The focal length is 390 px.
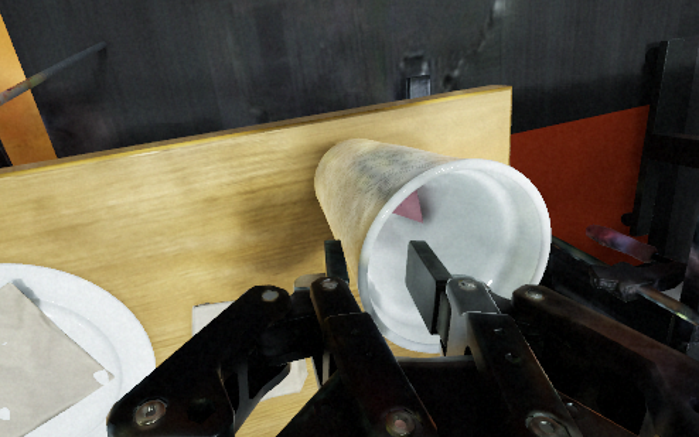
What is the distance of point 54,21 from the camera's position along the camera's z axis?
2.621 ft

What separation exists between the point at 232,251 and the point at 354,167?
0.436ft

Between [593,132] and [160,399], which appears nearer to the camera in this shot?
[160,399]

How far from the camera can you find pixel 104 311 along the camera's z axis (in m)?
0.28

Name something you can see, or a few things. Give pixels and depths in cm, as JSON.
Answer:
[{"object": "white plate", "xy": [78, 310], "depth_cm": 26.9}]

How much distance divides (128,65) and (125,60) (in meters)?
0.01

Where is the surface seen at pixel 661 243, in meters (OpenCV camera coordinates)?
(1.166, 0.092, 1.609)

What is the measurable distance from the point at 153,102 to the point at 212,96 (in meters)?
0.14

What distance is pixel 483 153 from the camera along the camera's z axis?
331mm

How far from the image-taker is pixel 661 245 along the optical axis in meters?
1.61

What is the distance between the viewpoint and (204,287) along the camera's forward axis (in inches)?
11.72

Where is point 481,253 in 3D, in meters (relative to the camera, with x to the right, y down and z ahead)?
(0.067, 0.018, 0.212)

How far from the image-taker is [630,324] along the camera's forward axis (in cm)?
57.0

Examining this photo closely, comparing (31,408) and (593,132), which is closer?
(31,408)

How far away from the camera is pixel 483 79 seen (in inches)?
45.67

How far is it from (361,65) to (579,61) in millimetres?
686

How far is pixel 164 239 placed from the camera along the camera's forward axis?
0.28 metres
